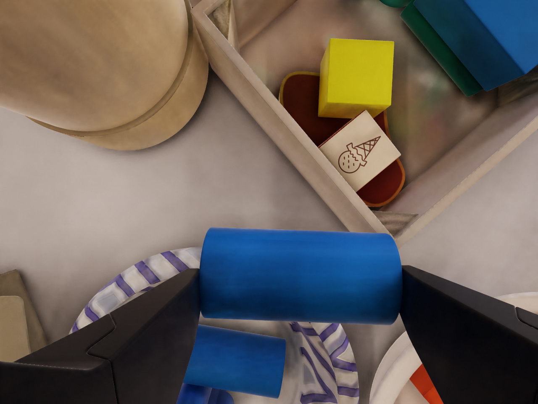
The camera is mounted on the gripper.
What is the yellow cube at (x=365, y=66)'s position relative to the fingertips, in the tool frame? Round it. Right 0.04 m; up 0.07 m; forward 0.07 m
